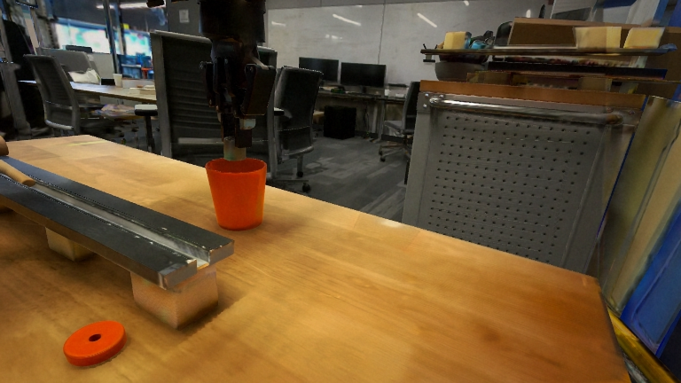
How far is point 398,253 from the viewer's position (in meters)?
0.407

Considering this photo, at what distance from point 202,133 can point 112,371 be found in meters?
1.392

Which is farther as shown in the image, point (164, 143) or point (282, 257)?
point (164, 143)

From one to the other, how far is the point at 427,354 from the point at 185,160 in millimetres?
1476

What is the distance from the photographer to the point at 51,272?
1.054 feet

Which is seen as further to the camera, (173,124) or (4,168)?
(173,124)

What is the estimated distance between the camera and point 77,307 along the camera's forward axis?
0.279m

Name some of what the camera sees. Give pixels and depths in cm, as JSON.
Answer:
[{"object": "wooden mallet", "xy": [14, 172], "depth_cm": 40.3}, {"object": "orange cup", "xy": [231, 178], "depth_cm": 39.7}, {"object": "long black slab", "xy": [176, 272], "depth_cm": 23.9}]

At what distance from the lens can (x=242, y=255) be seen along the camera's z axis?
1.232 feet

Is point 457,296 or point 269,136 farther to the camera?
point 269,136

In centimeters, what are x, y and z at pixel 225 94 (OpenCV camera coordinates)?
(-14.5, -12.3, 40.8)

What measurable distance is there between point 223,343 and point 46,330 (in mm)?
139

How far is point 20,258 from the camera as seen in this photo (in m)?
0.340

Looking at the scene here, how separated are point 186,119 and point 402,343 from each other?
142.6cm

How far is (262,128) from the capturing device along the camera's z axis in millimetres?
1629

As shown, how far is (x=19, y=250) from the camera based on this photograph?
354 mm

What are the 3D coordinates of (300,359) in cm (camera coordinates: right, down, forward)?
(-3.0, 12.7, 24.3)

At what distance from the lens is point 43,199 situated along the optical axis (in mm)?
347
